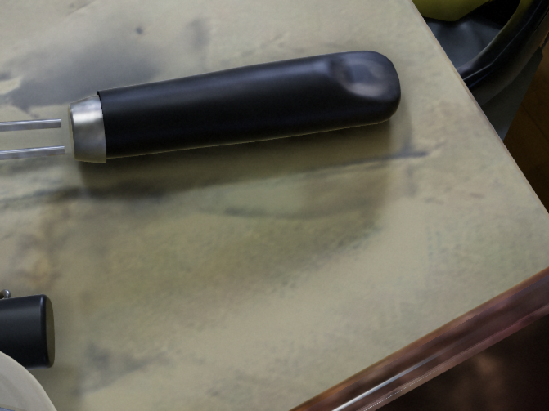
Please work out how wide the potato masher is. ~0.029 metres
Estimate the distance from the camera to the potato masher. ~0.806 metres
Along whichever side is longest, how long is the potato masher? ~0.130 metres
